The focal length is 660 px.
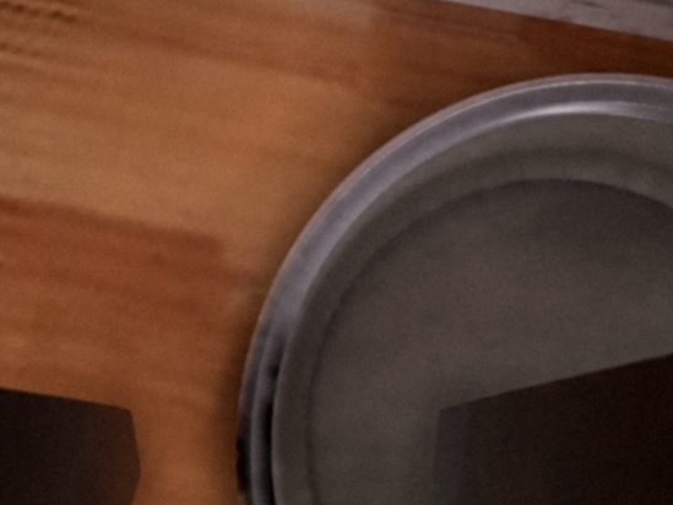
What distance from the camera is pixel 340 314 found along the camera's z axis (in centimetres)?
11.2

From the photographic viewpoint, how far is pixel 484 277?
113 millimetres

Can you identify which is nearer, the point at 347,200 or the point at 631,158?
the point at 347,200

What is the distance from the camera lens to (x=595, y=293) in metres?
0.113

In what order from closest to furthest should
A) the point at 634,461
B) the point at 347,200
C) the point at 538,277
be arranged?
the point at 634,461, the point at 347,200, the point at 538,277

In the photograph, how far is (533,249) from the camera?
0.375 feet

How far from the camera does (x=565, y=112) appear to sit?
0.099 meters

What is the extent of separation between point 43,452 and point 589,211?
9.3cm

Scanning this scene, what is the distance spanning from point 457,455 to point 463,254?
0.151 ft

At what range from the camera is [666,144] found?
0.348 ft

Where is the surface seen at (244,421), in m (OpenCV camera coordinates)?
(-0.012, 0.022, 0.084)

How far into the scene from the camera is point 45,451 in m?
0.061

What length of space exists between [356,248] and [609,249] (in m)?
0.044

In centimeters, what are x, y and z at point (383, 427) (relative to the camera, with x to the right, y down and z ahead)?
(0.8, 2.8, 10.8)

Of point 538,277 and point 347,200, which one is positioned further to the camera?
point 538,277

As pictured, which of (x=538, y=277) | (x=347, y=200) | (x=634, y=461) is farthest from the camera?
(x=538, y=277)

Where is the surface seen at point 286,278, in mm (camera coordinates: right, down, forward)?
(-7, 4, 88)

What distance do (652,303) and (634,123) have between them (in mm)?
31

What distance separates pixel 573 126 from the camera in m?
0.105

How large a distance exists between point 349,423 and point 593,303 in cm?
4.6

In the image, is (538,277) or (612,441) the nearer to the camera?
(612,441)

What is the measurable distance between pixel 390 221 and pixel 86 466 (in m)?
0.063

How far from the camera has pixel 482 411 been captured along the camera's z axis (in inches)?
2.53
